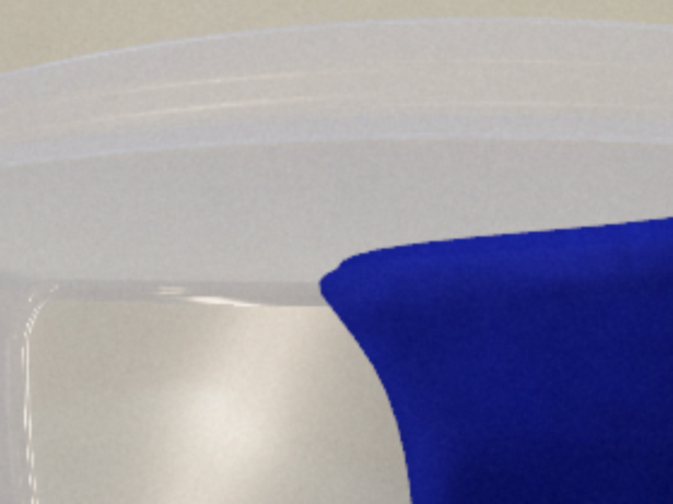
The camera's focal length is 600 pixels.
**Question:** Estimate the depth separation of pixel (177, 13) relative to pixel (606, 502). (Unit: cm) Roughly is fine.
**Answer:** Around 7 centimeters, I think.

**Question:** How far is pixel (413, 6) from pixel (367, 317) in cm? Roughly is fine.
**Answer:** About 10 centimeters apart.

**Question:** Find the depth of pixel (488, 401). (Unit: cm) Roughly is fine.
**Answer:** Its depth is about 8 centimeters.

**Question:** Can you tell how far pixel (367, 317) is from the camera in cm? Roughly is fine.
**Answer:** 6 centimeters or so.

